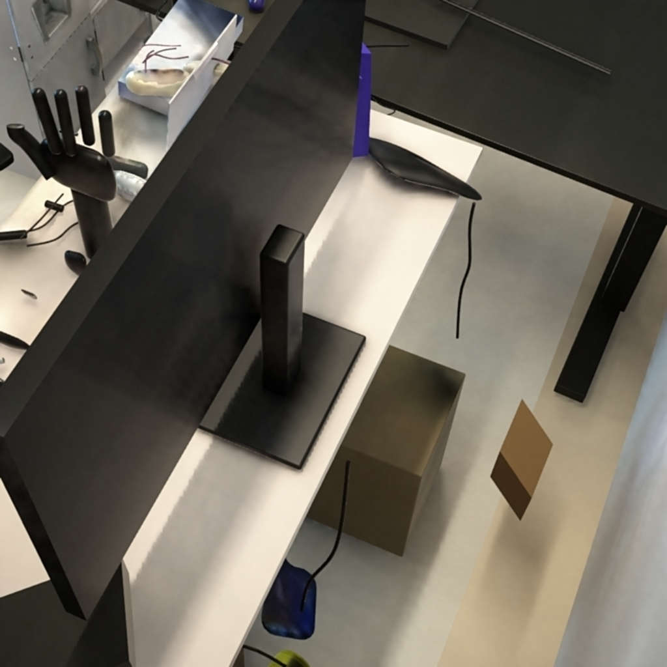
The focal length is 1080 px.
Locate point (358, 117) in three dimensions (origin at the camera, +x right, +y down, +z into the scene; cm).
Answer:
(3.6, -31.4, 156.6)

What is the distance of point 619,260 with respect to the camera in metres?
2.35

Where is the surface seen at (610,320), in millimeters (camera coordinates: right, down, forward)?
(630, -30, 2458)

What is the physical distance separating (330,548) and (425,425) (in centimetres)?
41.3

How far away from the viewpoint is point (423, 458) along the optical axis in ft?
6.18

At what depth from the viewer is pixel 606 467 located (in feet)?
7.56

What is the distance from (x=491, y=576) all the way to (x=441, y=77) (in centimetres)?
98.1

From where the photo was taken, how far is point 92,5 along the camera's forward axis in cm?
250.3

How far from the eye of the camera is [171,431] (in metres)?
1.16

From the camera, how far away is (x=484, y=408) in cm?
237.2

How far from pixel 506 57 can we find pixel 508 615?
3.500 feet

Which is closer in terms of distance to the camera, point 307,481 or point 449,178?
point 307,481

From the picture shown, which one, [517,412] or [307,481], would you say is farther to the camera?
[517,412]

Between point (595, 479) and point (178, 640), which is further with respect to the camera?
point (595, 479)

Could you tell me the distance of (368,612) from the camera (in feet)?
6.93

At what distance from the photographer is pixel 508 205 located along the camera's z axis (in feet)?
8.84

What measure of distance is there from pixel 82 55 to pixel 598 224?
4.300 feet
